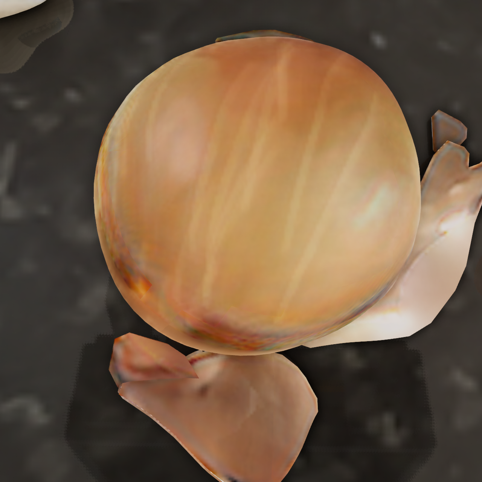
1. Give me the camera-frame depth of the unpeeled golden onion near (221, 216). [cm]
around 7.5 cm
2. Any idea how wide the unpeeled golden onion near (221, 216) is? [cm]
around 4.9 cm
